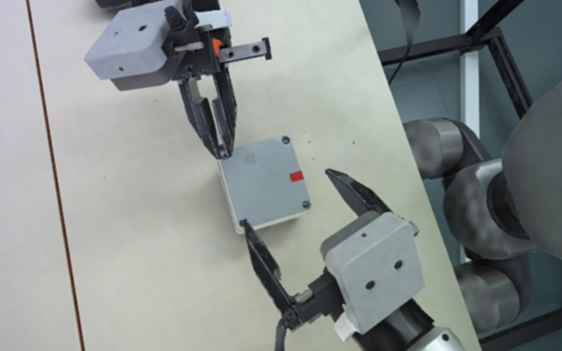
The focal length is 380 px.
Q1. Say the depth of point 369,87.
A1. 47.4 cm.

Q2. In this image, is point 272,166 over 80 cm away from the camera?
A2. No.

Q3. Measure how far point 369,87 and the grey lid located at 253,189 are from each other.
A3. 21.5 cm.

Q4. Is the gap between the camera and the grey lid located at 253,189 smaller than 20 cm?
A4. No.

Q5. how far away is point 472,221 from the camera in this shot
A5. 51.5 cm.

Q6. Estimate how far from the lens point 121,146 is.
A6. 41.5 cm.

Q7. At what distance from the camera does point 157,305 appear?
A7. 38.3 cm.

